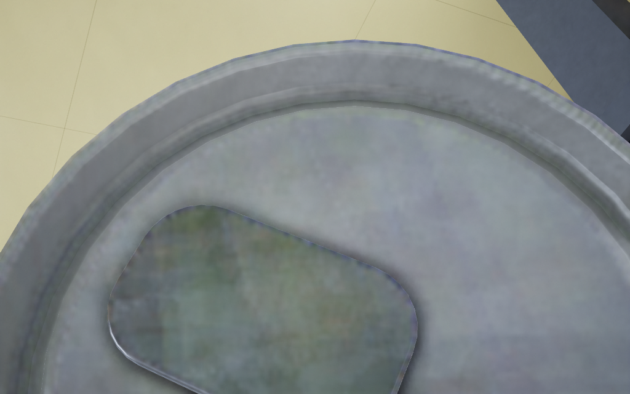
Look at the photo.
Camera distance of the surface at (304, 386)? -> roughly 5.0 cm
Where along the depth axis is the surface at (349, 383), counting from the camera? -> roughly 5.0 cm
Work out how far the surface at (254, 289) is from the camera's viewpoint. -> roughly 5.3 cm
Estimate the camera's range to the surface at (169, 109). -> roughly 6.1 cm
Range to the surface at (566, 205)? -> roughly 5.7 cm
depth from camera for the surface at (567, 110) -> roughly 5.8 cm
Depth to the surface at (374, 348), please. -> roughly 5.1 cm
